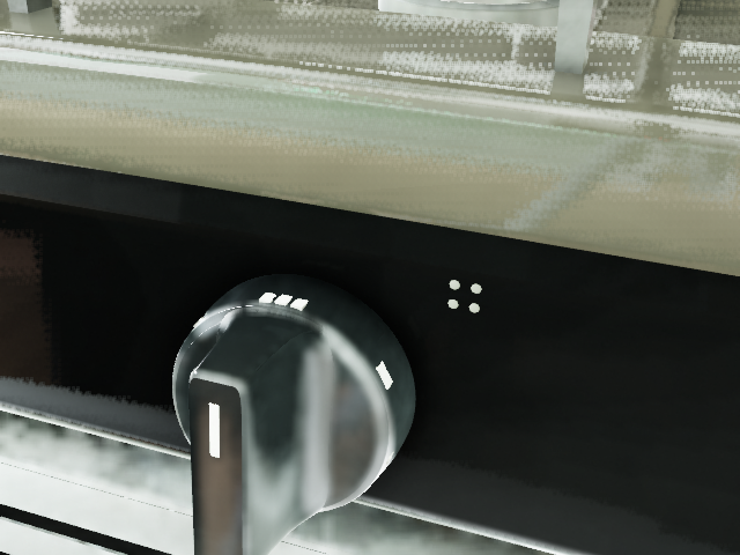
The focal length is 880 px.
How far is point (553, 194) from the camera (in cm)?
14.8
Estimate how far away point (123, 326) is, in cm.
20.9
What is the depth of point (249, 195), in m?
0.185
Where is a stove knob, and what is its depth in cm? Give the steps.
Location: (288, 434)
Edge pixels: (277, 274), (311, 516)
Apparent span = sqrt((311 - 277)**2 + (516 - 274)**2) = 244 px
Real span ~ 5.2 cm
Distance = focal length * real span / apparent span = 880 * 5.2 / 244 = 18.8 cm
